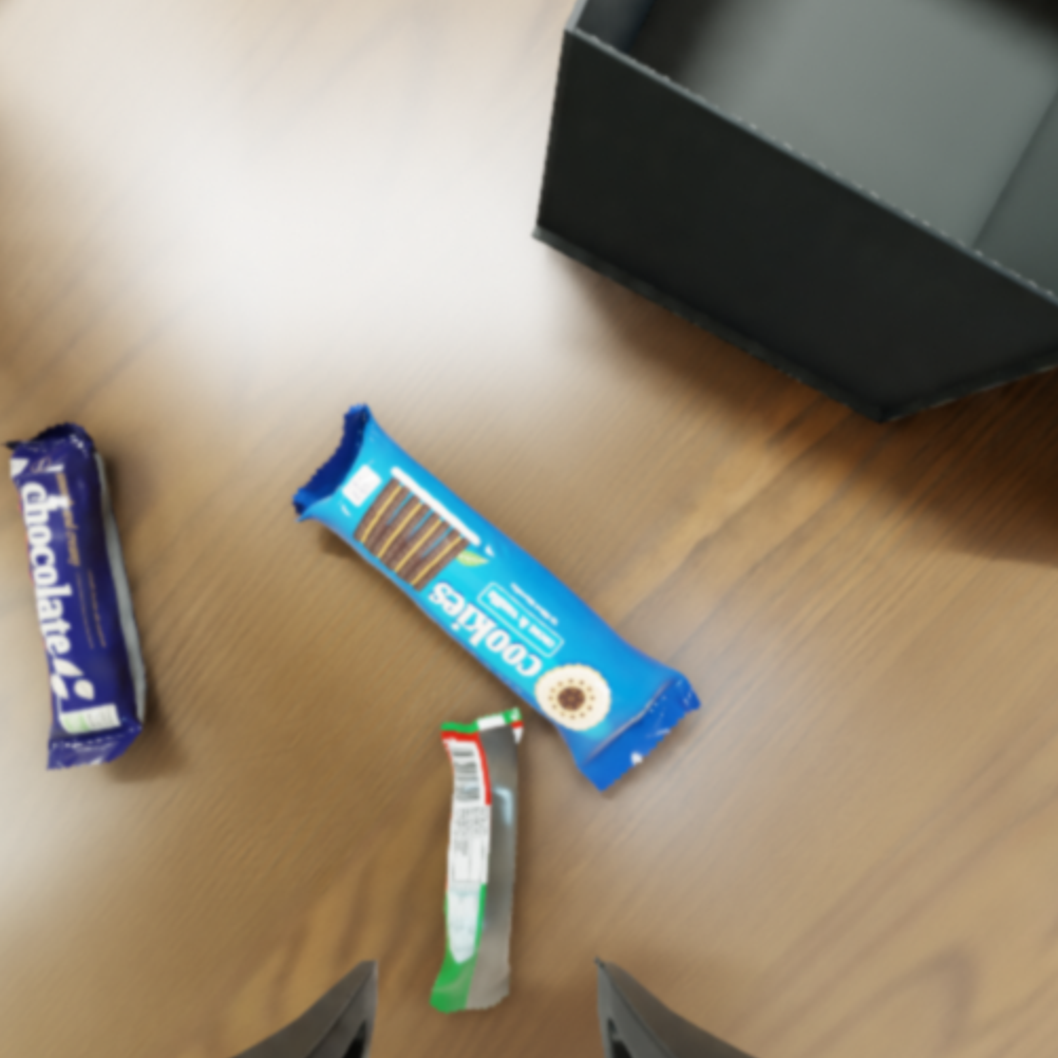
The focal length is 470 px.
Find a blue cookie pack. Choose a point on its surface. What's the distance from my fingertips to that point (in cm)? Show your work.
Where the fingertips would meet: at (487, 983), depth ≈ 12.8 cm
Blue cookie pack: at (465, 573), depth ≈ 17.8 cm
Forward = object depth − fingertip depth = 17.8 − 12.8 = 5.0 cm
Right of the fingertips ≈ -0.9 cm
Down from the fingertips ≈ -11.4 cm
Distance = √(forward² + right² + down²) = √(5.0² + (-0.9)² + (-11.4)²) = 12.5 cm
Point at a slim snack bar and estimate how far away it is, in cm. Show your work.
Pixel: (476, 754)
Edges: (468, 1009), (482, 718)
Size in the image = √((482 − 468)² + (1009 − 718)²) = 291 px
Actual size ≈ 13.5 cm
Distance from the camera = focal length × actual size ÷ size in the image = 470 × 13.5 ÷ 291 = 21.8 cm
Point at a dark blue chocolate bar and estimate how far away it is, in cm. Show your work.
Pixel: (77, 632)
Edges: (54, 426), (102, 761)
Size in the image = √((102 − 54)² + (761 − 426)²) = 338 px
Actual size ≈ 14.5 cm
Distance from the camera = focal length × actual size ÷ size in the image = 470 × 14.5 ÷ 338 = 20.2 cm
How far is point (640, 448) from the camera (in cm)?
21.6
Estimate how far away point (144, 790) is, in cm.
22.4
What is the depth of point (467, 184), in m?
0.208
